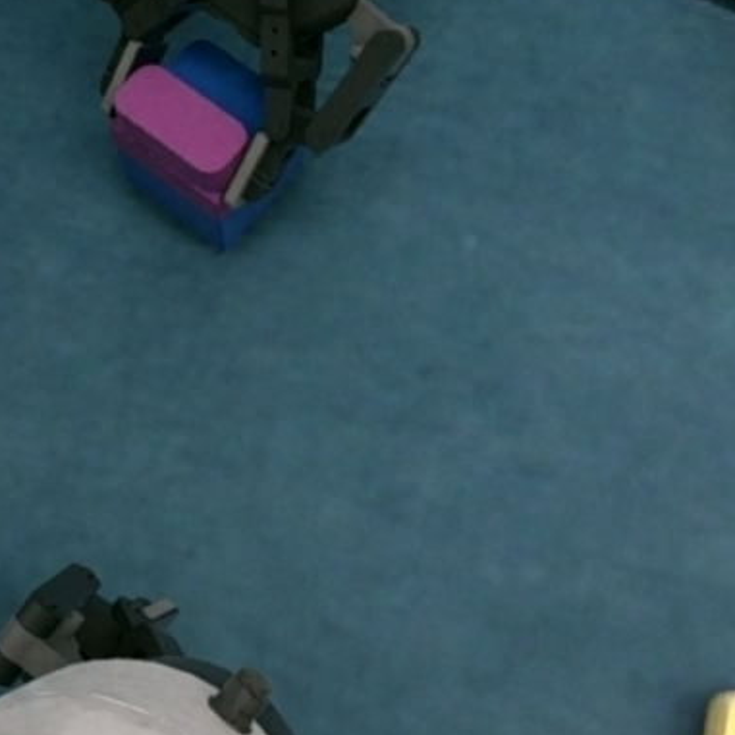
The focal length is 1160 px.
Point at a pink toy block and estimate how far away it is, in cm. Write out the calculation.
Pixel: (166, 122)
Edges: (117, 90), (231, 174)
Apparent span = sqrt((231 - 117)^2 + (174 - 90)^2) = 142 px
Actual span ≈ 6.0 cm
Depth = focal length * actual span / apparent span = 1160 * 6.0 / 142 = 49.0 cm
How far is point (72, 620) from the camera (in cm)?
33.7
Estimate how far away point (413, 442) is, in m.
0.517
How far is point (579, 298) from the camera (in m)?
0.546
